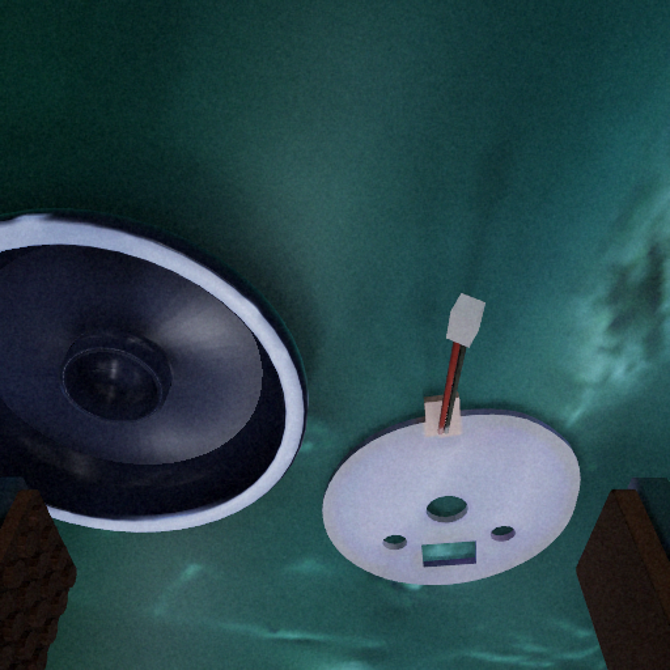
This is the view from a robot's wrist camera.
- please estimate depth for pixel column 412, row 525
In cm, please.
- Approximately 13.5 centimetres.
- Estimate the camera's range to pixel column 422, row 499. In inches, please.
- Maybe 5.1 inches.
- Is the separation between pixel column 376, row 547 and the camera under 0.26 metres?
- Yes
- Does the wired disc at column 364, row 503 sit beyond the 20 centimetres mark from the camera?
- No
